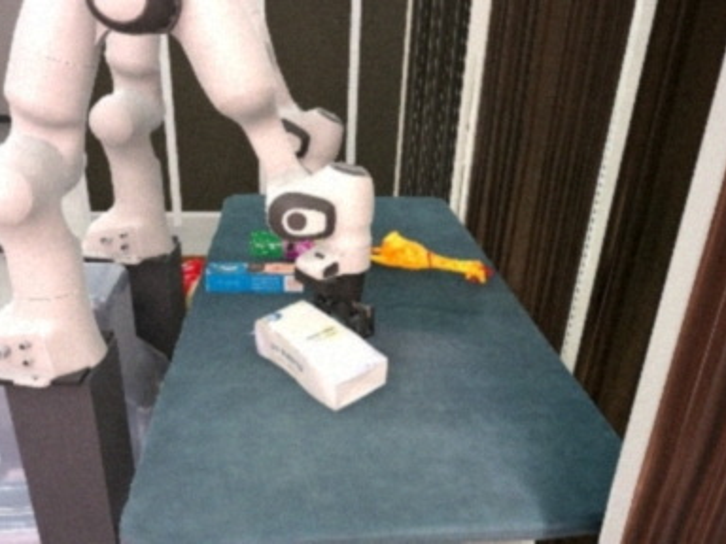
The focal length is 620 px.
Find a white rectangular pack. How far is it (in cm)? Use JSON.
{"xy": [320, 354], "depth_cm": 101.9}
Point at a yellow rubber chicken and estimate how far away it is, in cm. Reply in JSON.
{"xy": [394, 248], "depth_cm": 150.7}
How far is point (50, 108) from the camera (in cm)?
87.0
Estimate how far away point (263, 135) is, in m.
1.03
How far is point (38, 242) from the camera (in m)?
0.94
